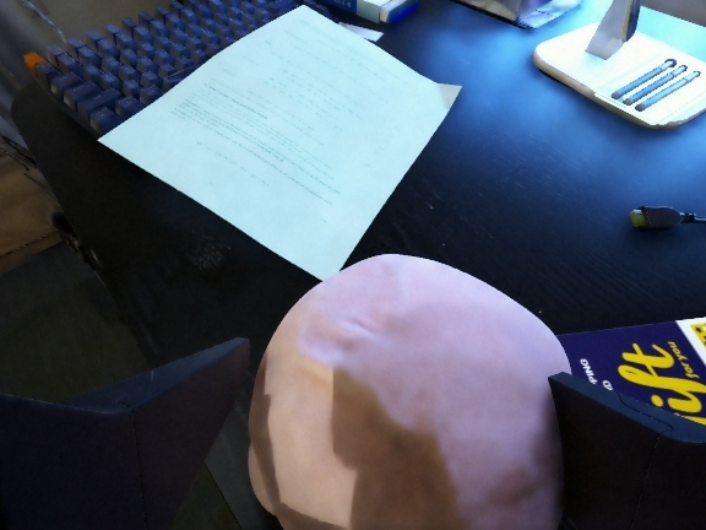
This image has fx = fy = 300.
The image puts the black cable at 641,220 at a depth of 10 inches.
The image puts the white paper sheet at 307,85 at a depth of 12 inches.
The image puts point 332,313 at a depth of 4 inches.
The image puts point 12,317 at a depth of 37 inches.
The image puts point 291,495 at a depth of 3 inches.
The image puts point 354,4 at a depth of 17 inches.
